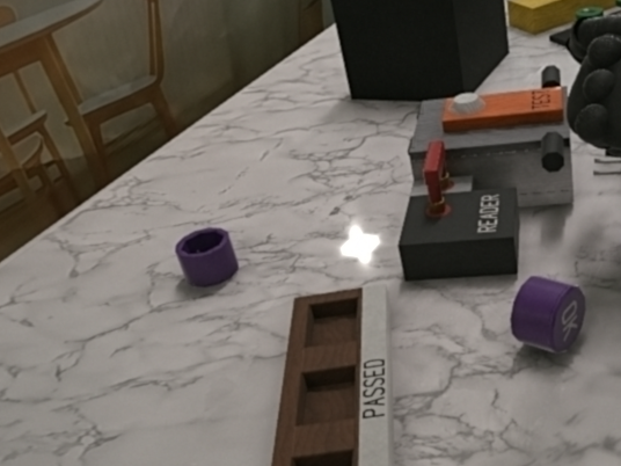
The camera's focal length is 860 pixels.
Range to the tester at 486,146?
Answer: 689 millimeters
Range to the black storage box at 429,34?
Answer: 900 millimeters
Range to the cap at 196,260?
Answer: 697 millimeters
